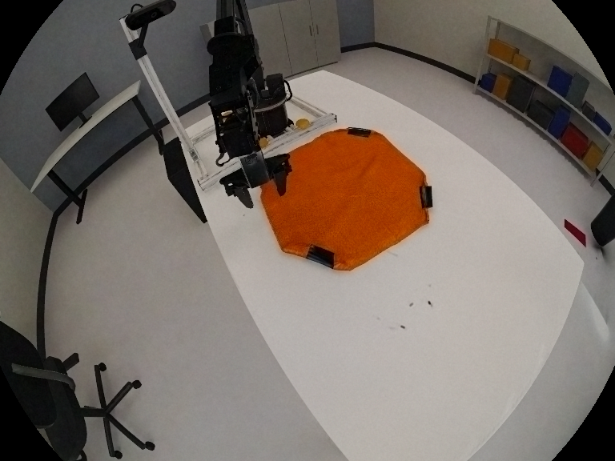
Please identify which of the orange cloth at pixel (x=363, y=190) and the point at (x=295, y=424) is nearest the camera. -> Pretty sure it's the orange cloth at pixel (x=363, y=190).
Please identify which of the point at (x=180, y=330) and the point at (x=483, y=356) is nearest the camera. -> Pretty sure it's the point at (x=483, y=356).
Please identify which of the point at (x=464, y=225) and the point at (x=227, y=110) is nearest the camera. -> Pretty sure it's the point at (x=227, y=110).
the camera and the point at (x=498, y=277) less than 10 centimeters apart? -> No.
